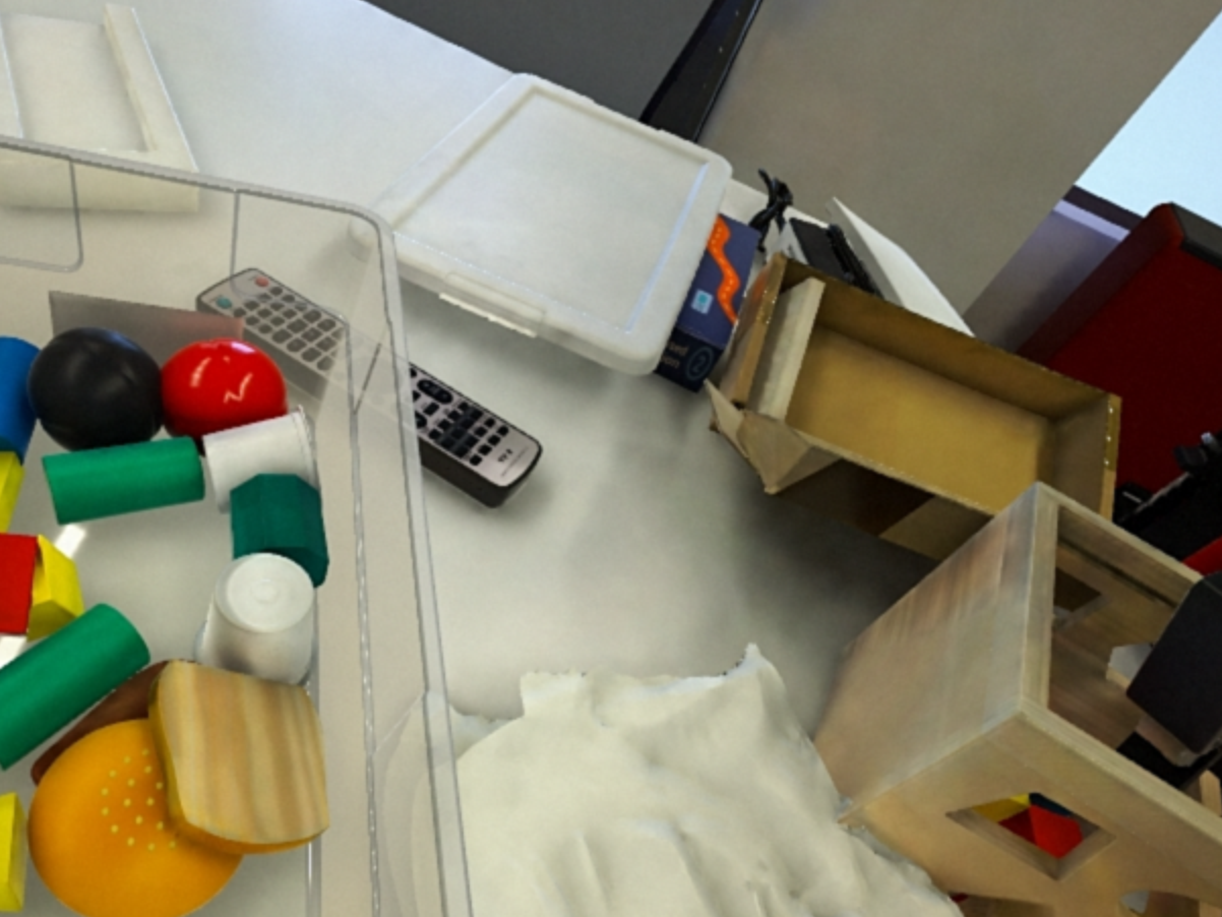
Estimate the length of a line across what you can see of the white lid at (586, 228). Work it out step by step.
Actual size ≈ 20.3 cm
Endpoints: (421, 158), (695, 275)
Size in pixels = √((695 − 421)² + (275 − 158)²) = 298 px
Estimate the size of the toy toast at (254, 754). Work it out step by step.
Actual size ≈ 6.3 cm
Endpoints: (158, 760), (325, 750)
Size in pixels = √((325 − 158)² + (760 − 750)²) = 167 px
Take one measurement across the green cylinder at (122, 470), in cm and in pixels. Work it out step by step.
Actual size ≈ 3.0 cm
Endpoints: (118, 445), (130, 514)
Size in pixels = √((130 − 118)² + (514 − 445)²) = 70 px
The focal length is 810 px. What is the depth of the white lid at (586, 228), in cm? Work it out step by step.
Distance from the camera = focal length × actual size ÷ size in pixels = 810 × 20.3 ÷ 298 = 55.2 cm
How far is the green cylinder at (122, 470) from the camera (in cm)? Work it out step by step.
Distance from the camera = focal length × actual size ÷ size in pixels = 810 × 3.0 ÷ 70 = 34.7 cm
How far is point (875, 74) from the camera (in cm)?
174.9
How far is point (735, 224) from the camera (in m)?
0.645
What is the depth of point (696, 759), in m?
0.329
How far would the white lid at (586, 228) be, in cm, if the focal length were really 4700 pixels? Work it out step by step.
Distance from the camera = focal length × actual size ÷ size in pixels = 4700 × 20.3 ÷ 298 = 320.2 cm
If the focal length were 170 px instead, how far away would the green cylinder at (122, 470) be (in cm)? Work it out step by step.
Distance from the camera = focal length × actual size ÷ size in pixels = 170 × 3.0 ÷ 70 = 7.3 cm
